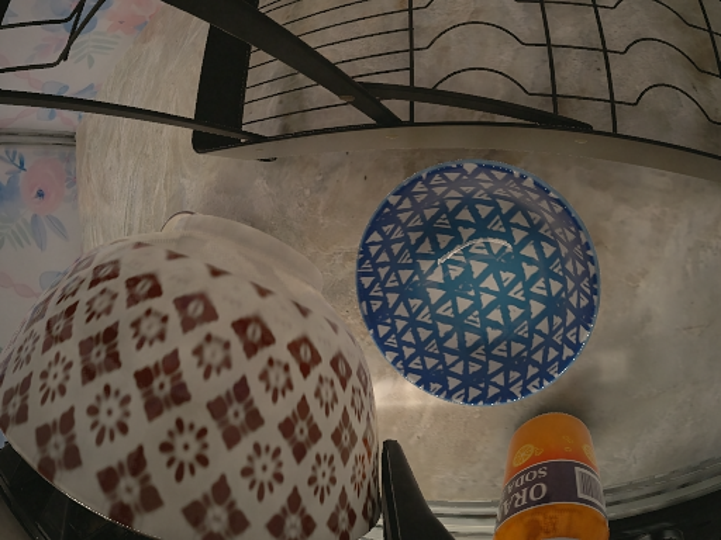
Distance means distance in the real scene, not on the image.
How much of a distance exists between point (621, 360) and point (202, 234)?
24.6 cm

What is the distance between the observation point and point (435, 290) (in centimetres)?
19.4

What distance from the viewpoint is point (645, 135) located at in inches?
5.78

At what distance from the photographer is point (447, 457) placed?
0.780 ft

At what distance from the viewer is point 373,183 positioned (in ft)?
0.78

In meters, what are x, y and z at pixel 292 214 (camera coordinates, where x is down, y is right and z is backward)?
(-0.046, -0.057, -0.272)

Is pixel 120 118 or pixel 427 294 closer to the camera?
pixel 427 294

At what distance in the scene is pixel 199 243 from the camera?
6.5 centimetres

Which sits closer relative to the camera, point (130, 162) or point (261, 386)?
point (261, 386)

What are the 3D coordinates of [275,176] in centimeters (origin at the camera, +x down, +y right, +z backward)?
(-8.1, -7.4, -27.5)

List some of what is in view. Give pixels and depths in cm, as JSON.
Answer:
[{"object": "black dish rack", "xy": [207, 134], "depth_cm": 22.6}, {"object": "blue patterned bowl", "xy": [499, 279], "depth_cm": 17.9}]

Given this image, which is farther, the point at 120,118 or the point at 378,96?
the point at 120,118

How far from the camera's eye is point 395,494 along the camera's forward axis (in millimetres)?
64

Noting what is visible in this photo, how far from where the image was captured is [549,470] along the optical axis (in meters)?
0.14

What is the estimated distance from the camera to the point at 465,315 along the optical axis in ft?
0.62

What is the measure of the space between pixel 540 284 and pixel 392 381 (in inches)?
5.48

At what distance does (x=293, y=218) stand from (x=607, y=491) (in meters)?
0.38

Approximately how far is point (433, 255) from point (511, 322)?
6.0cm
